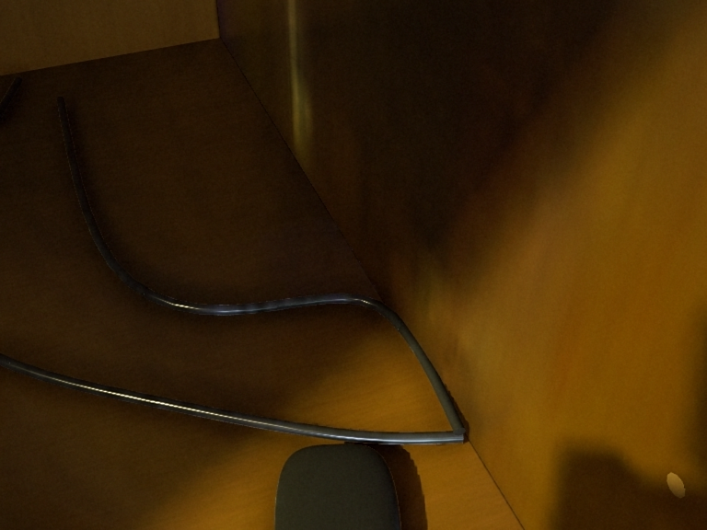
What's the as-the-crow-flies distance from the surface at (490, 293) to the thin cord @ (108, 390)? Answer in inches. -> The estimated distance from the thin cord @ (108, 390) to the surface at (490, 293) is 4.8 inches.
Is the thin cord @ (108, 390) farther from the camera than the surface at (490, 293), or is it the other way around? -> Ranking the thin cord @ (108, 390) and the surface at (490, 293) by depth, the farther comes out as the thin cord @ (108, 390).
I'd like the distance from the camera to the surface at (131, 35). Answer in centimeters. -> The camera sees the surface at (131, 35) at a depth of 40.9 centimeters.
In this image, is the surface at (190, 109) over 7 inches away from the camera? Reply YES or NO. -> YES
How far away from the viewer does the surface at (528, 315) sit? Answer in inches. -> In camera coordinates, the surface at (528, 315) has a depth of 7.7 inches.
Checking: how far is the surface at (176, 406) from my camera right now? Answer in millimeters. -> The camera sees the surface at (176, 406) at a depth of 251 millimeters.
